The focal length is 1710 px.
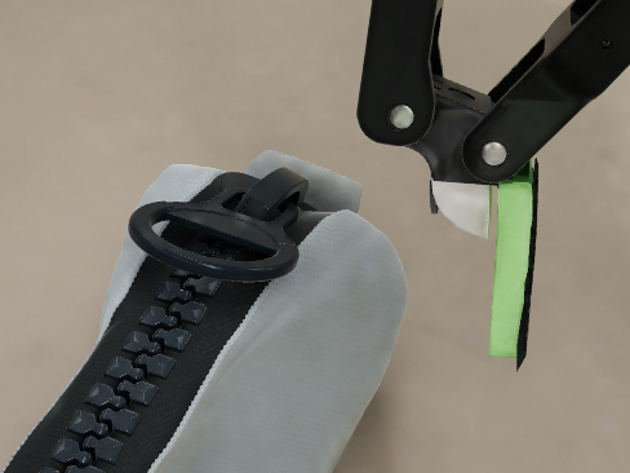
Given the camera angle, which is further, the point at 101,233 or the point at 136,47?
the point at 136,47

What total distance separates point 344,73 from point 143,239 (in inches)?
7.81

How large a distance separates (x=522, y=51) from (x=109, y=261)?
16.7cm

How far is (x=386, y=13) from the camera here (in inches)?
12.54

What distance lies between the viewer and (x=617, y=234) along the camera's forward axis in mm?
547

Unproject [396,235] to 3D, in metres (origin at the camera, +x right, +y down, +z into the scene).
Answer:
(0.026, 0.000, 0.540)

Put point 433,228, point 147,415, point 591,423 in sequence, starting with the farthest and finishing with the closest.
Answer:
point 433,228 → point 591,423 → point 147,415

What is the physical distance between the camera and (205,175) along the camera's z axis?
45.3cm

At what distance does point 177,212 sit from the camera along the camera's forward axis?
0.419 meters

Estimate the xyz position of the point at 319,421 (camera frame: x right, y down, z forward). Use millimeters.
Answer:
(1, 48, 447)

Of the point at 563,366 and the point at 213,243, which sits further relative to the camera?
the point at 563,366

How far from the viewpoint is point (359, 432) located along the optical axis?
1.622ft

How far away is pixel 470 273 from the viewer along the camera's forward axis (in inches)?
20.98

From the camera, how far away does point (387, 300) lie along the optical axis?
0.449 metres

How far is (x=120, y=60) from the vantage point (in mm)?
578

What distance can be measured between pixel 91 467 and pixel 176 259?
51 millimetres

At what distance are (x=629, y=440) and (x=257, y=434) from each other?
0.414ft

